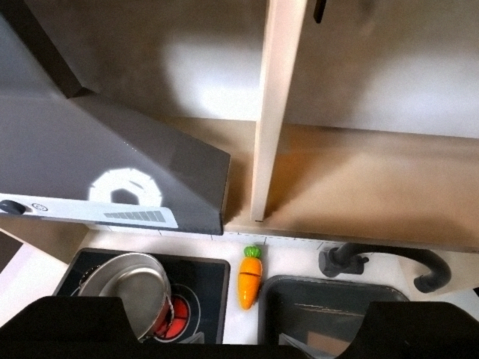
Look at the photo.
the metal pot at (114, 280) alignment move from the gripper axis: left by 20.8 centimeters and down by 10.6 centimeters
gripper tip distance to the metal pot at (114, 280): 29.8 centimeters
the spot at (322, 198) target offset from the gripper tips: right by 5.4 centimeters, up by 8.6 centimeters and forward by 2.7 centimeters
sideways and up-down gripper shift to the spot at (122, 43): left by 8.8 centimeters and up by 19.3 centimeters
